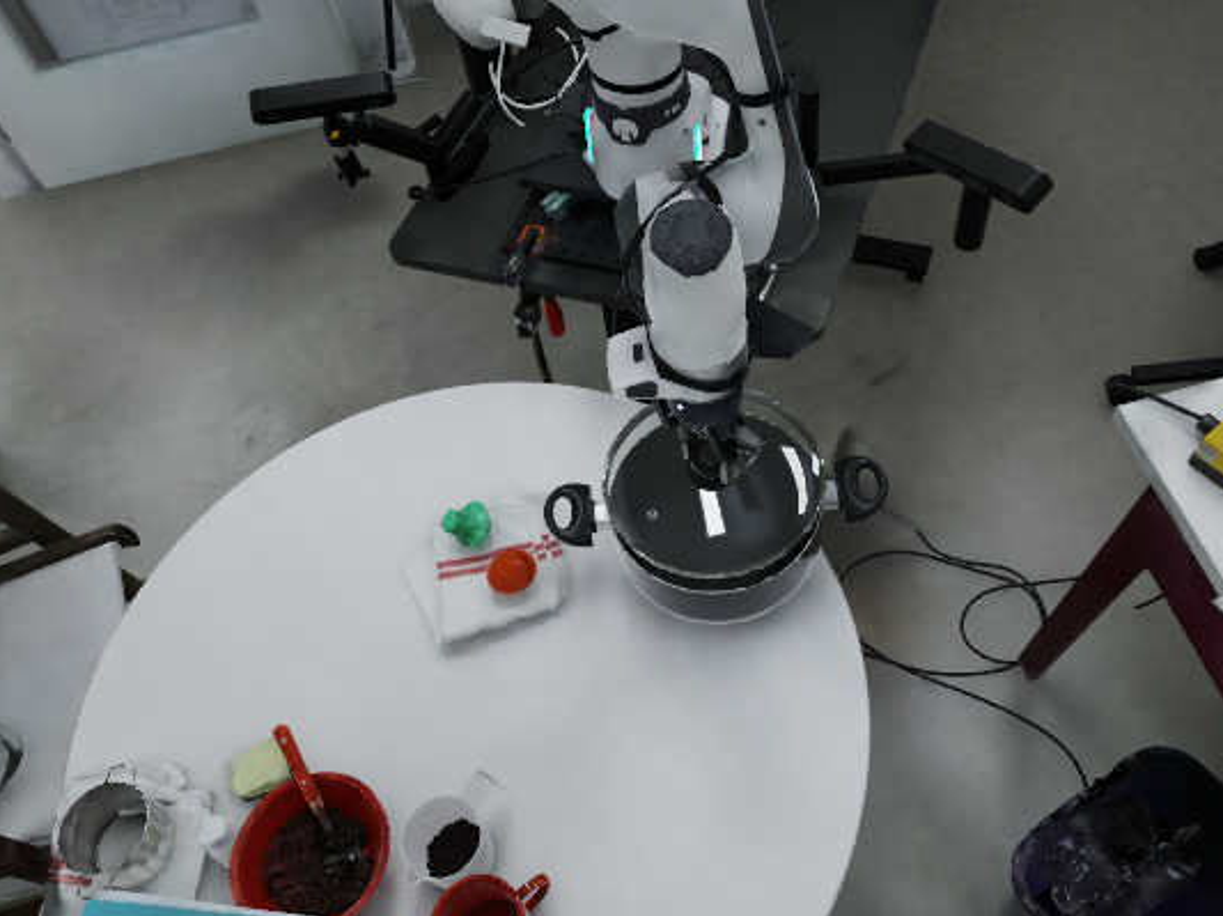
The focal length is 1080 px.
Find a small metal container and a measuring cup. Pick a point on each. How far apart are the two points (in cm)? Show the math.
Small metal container: pixel (111, 843), depth ~ 115.5 cm
Measuring cup: pixel (423, 816), depth ~ 108.6 cm
Difference across the image ~ 35.4 cm
Depth difference = 115.5 - 108.6 = 6.9 cm
Straight-line distance = sqrt(difference across the image**2 + depth difference**2) = sqrt(35.4**2 + 6.9**2) = 36.1 cm
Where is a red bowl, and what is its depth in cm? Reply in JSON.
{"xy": [244, 852], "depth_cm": 109.7}
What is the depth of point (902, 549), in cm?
209.7
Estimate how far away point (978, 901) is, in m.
1.736
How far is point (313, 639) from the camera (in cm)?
127.9
